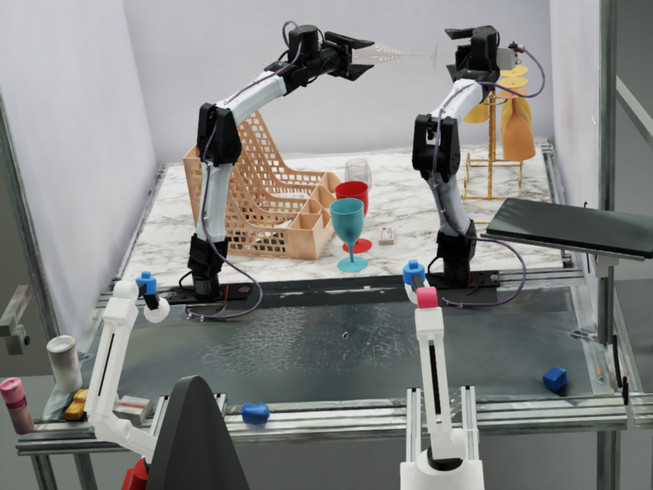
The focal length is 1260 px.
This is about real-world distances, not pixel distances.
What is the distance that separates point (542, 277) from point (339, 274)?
0.498m

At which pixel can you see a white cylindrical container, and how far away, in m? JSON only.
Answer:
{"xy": [70, 382], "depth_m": 2.769}

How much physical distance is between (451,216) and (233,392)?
647 millimetres

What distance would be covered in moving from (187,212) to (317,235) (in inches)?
19.11

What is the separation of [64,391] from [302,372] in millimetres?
529

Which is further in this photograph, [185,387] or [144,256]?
[144,256]

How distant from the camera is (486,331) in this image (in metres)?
2.834

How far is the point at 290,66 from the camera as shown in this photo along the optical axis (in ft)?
9.982

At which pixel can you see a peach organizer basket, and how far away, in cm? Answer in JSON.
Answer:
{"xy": [303, 242], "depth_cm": 317.8}

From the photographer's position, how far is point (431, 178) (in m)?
2.825

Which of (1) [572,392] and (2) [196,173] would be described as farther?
(2) [196,173]

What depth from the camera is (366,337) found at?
286.2 cm

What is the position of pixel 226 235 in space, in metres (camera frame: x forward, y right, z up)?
(3.240, -0.256, 0.025)

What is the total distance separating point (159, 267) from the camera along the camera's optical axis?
324.6 centimetres

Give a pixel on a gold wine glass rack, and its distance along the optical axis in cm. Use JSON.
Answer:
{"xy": [491, 124], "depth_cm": 318.5}

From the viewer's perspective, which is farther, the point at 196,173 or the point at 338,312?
the point at 196,173

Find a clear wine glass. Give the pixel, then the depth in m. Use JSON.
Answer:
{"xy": [377, 51], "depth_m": 3.168}

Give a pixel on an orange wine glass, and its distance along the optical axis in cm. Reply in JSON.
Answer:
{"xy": [513, 143], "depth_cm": 315.8}

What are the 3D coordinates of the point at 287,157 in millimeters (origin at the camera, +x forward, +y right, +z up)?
(3776, -117, 262)

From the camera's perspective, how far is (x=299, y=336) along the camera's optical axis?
2.893 meters

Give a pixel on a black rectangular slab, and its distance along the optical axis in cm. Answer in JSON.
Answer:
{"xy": [638, 238], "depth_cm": 240.4}

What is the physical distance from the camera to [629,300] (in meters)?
2.885

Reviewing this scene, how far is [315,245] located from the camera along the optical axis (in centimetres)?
318.0
